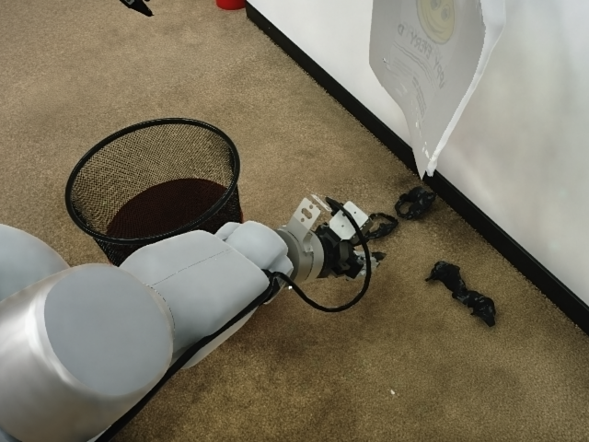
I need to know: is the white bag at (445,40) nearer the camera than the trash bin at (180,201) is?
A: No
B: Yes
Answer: B
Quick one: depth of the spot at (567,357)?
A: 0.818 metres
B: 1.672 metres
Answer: A
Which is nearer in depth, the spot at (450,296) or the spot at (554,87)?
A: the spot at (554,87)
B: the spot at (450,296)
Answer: A
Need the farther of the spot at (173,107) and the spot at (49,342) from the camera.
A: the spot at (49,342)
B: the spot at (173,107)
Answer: B
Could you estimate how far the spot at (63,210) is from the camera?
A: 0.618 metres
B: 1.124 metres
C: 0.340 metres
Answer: B
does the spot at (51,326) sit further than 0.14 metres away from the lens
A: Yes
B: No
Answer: A
